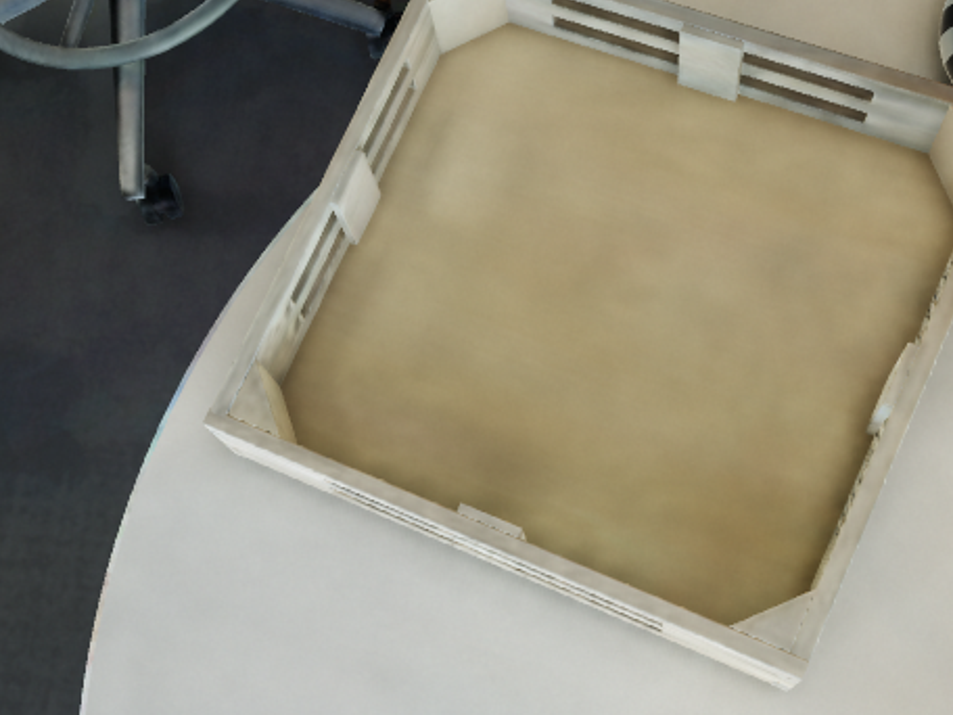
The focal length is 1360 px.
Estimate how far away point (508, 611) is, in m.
0.664
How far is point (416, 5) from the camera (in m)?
0.686
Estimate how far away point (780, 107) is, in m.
0.689
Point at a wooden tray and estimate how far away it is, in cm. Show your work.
Pixel: (663, 237)
Edges: (332, 157), (917, 403)
Size in the image = √((917 − 332)² + (403 − 157)²) = 635 px
Physical size ≈ 29.9 cm
Depth = focal length × physical size / size in the image = 1360 × 29.9 / 635 = 64.0 cm
